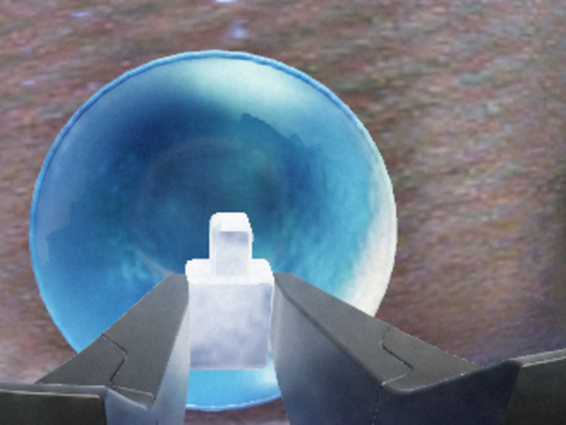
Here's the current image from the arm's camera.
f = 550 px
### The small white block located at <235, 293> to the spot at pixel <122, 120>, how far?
Estimated: 0.067 metres.

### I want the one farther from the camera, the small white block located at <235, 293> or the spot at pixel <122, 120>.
The spot at pixel <122, 120>, by depth.

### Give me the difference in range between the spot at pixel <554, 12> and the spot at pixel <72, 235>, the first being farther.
Estimated 0.043 metres.

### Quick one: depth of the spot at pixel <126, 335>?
Looks like 0.073 metres.

